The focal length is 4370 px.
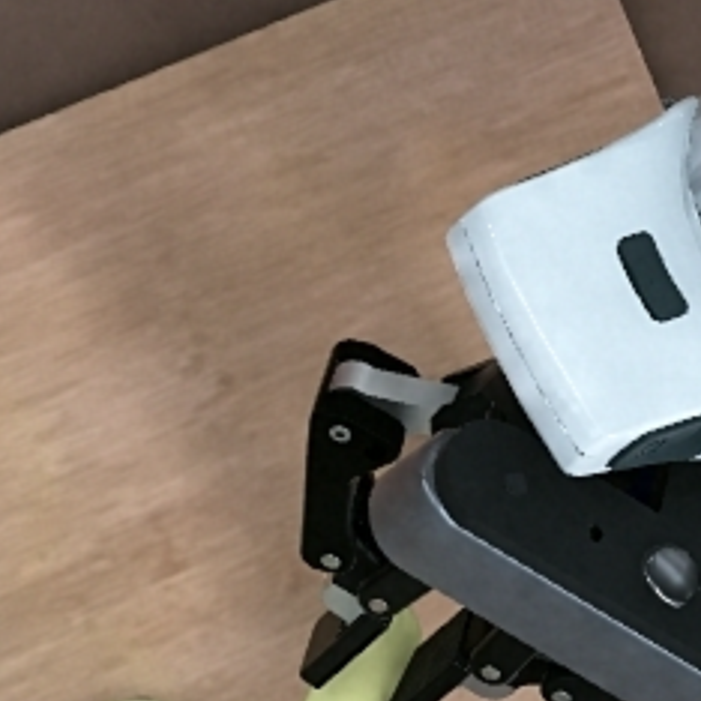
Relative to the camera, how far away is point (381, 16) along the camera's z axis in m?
1.223

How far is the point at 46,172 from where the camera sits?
118.4 centimetres

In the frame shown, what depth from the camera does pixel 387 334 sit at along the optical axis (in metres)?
1.215

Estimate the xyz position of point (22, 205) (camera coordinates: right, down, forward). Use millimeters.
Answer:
(-89, -39, 1181)

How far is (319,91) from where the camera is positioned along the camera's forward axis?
1.214 meters

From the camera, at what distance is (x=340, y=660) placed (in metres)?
1.126

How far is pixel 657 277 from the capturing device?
95.4 cm

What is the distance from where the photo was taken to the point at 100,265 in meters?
1.187

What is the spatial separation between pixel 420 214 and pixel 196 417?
89 mm

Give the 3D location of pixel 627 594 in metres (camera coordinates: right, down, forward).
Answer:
(0.061, 0.054, 0.962)

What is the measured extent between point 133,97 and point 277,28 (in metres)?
0.047

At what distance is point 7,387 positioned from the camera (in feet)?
3.855

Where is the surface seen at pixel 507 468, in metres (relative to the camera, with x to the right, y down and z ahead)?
(0.035, 0.026, 0.959)

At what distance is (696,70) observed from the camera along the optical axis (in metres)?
1.273

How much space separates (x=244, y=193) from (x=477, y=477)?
265 millimetres
